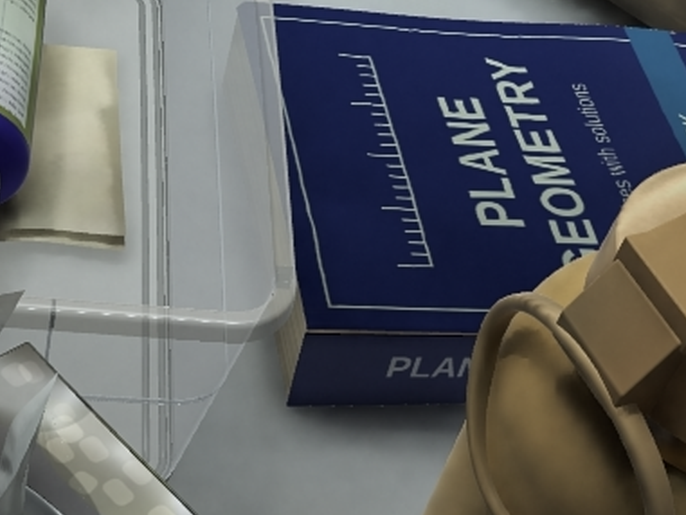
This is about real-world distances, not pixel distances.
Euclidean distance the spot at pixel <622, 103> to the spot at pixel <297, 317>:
20.2 cm
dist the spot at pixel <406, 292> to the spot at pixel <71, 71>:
19.8 cm
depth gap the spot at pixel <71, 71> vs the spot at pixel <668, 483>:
36.4 cm
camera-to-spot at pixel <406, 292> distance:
53.8 cm
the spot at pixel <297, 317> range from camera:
52.9 cm
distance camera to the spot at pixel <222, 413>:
53.6 cm
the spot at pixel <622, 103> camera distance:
64.6 cm
